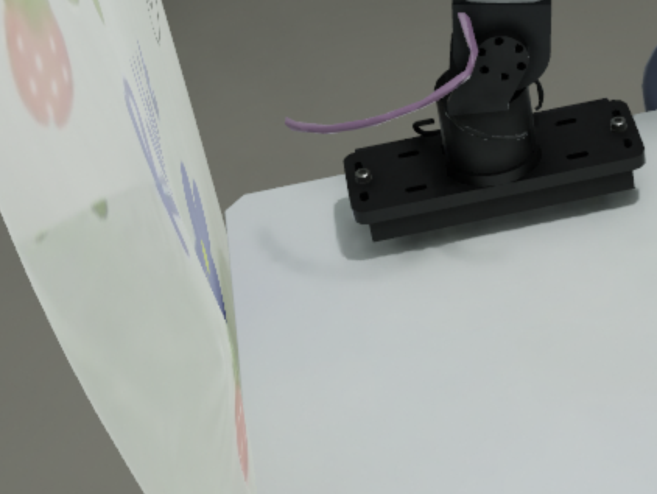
**Question:** does the point at x=537, y=139 exceed 2m in distance from the camera
Options: Yes | No
**Answer:** No

**Question:** The point at x=404, y=56 or the point at x=301, y=435: which one is farther away from the camera?
Options: the point at x=404, y=56 | the point at x=301, y=435
**Answer:** the point at x=404, y=56

**Question:** Range to the point at x=361, y=183?
Options: 2.25m | 1.39m
**Answer:** 1.39m

**Question:** Say how far the point at x=404, y=56 is from the point at x=361, y=183.
Options: 2.57m | 4.24m | 6.98m | 1.56m
**Answer:** 1.56m

**Question:** Give me the depth of the point at x=254, y=21.
Options: 3.07m | 1.71m
**Answer:** 3.07m

**Question:** Is the point at x=366, y=469 more remote from the camera than the point at x=223, y=165?
Options: Yes | No
**Answer:** No

